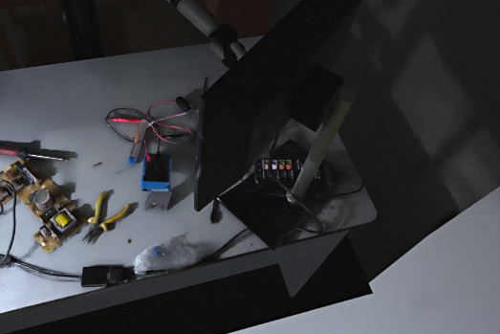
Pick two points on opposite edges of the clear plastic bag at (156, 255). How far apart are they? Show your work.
Real size ~ 12.2 cm
Opposite edges: (132, 262), (188, 247)
Size in the image = sqrt((188 - 132)**2 + (262 - 247)**2) = 58 px
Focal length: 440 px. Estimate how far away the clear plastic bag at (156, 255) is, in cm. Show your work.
Distance from the camera = focal length * real size / size in the image = 440 * 12.2 / 58 = 92.6 cm
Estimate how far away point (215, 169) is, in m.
0.709
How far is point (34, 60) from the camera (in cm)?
221.8
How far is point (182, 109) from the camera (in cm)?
118.3
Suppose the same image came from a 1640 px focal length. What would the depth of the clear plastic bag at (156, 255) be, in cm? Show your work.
Distance from the camera = focal length * real size / size in the image = 1640 * 12.2 / 58 = 345.0 cm
